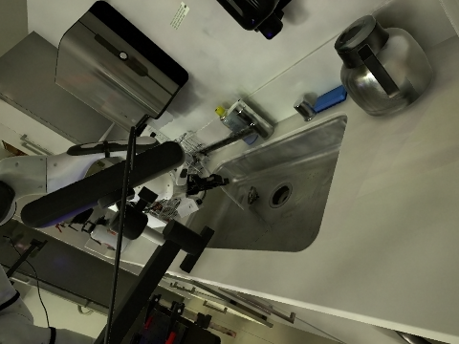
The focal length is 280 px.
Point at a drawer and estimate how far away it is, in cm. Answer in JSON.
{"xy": [203, 288], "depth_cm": 128.2}
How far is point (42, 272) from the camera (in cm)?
195.7
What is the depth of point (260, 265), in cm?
66.2
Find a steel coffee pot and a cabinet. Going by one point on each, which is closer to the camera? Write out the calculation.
Steel coffee pot: pixel (379, 71), depth ≈ 52.7 cm
Cabinet: pixel (2, 114), depth ≈ 120.4 cm
Compare the depths: 52.7 < 120.4
Closer: steel coffee pot
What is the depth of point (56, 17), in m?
1.059
